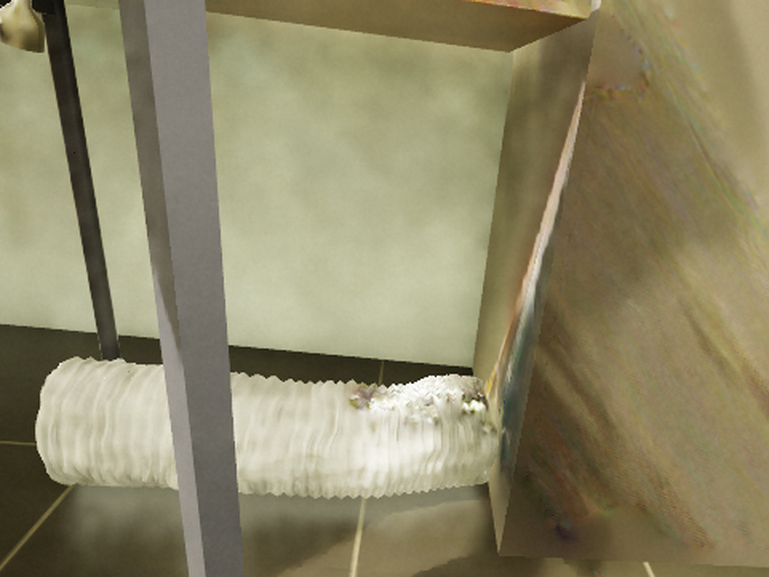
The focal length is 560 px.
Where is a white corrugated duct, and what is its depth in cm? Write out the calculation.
Location: (286, 443)
Opposite edges: (363, 497), (364, 383)
Apparent size = √((364 - 363)² + (497 - 383)²) = 114 px
True size ≈ 19.3 cm
Distance = focal length × true size / apparent size = 560 × 19.3 / 114 = 94.8 cm
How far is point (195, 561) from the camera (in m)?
0.60
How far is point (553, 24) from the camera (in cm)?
66.6
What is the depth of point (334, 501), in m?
1.00
